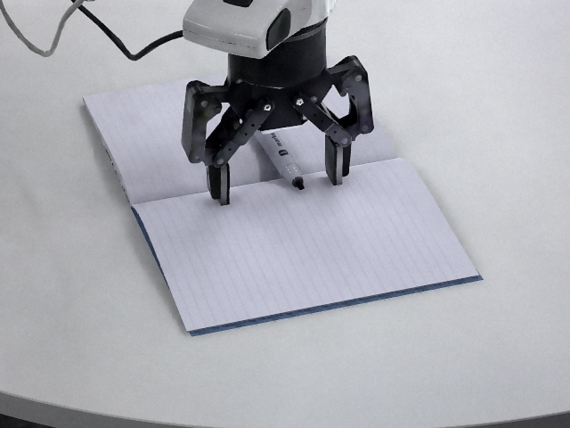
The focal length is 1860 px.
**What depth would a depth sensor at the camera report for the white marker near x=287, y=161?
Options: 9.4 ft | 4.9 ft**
4.9 ft

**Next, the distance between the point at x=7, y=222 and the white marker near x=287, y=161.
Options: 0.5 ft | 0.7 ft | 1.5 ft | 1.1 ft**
0.7 ft

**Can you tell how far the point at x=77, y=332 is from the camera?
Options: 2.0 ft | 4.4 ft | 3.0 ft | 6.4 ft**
4.4 ft

